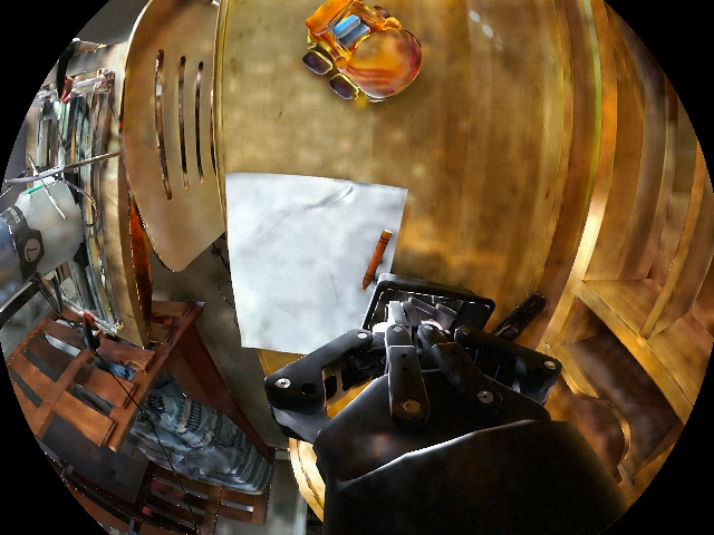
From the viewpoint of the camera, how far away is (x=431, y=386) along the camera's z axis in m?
0.08

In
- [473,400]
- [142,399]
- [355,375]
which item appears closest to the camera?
[473,400]

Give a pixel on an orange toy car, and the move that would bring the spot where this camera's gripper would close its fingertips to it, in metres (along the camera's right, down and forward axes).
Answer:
(386,59), offset (-0.003, -0.214, -0.004)

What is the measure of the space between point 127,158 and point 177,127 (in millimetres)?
96

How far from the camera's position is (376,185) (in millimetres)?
273

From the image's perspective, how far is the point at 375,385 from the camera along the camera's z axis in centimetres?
8.6

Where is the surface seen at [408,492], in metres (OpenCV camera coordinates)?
(0.008, 0.037, 0.029)

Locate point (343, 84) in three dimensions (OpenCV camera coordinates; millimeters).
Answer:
(-13, -177, 198)

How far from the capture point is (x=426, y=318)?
1.188ft

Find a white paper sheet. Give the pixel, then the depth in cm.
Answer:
[275, 256], 31.2 cm

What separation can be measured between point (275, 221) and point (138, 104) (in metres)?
0.24

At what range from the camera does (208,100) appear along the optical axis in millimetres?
288

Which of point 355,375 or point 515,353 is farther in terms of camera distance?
point 355,375

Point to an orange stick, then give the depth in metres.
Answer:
(377, 258), 0.310 metres

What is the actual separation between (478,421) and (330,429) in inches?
1.82

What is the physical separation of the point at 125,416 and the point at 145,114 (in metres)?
1.06

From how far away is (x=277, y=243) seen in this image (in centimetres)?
30.2

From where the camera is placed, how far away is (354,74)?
17.6 centimetres

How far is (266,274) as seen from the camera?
0.32 m

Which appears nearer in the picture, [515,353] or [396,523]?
[396,523]
